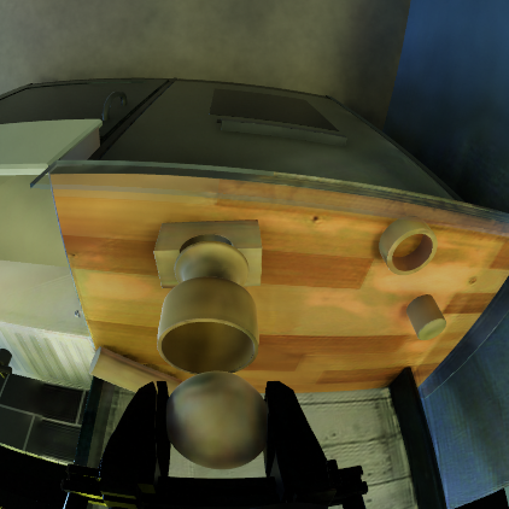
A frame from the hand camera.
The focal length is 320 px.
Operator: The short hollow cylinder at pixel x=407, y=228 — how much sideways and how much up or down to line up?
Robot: Translate 120 millimeters right and 47 millimeters up.
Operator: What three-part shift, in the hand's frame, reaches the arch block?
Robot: It's 6 millimeters right, 43 millimeters up and 89 millimeters forward.
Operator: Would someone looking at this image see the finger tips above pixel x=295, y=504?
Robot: Yes.
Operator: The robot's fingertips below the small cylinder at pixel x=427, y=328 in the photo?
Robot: Yes.
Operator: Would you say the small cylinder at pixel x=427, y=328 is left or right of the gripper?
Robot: Right, I think.
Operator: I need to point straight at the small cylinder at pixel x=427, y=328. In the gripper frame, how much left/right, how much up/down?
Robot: In the gripper's frame, pointing the fingers straight at the small cylinder at pixel x=427, y=328 calls for a shift of 170 millimeters right and 40 millimeters down.
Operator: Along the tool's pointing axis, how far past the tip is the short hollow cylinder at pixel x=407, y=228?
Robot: Something like 88 millimeters.
